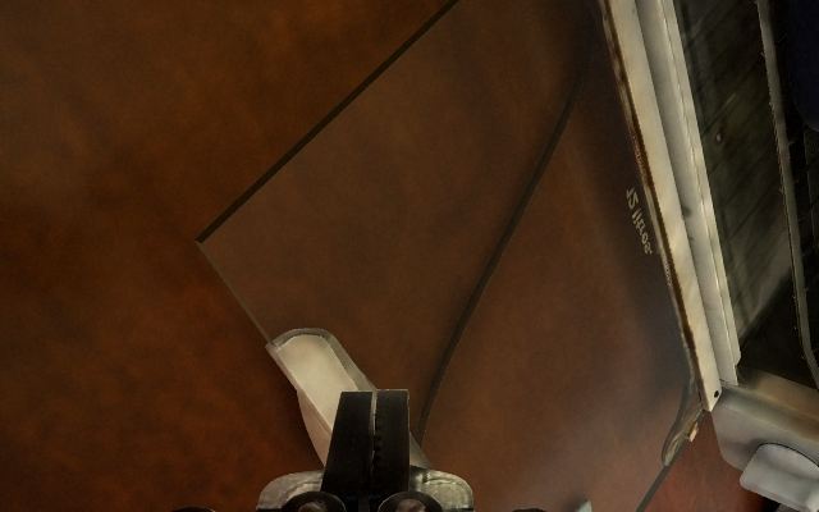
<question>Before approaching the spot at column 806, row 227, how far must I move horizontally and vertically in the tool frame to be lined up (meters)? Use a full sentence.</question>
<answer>In gripper coordinates, pointing the fingers straight at the spot at column 806, row 227 calls for a shift of 0.223 meters to the right and 0.055 meters down.</answer>
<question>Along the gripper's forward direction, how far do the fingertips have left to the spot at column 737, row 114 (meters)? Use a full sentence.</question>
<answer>The axial distance from the jaws to the spot at column 737, row 114 is 0.208 meters.</answer>
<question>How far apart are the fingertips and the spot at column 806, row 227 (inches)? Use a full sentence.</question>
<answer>From the fingertips, the distance to the spot at column 806, row 227 comes to 13.9 inches.</answer>
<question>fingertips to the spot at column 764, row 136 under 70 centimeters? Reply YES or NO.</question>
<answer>YES</answer>
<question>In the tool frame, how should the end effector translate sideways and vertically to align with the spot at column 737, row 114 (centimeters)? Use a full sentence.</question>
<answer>The alignment correction needed for the spot at column 737, row 114 in gripper coordinates is 15.2 centimeters to the right and 2.1 centimeters up.</answer>
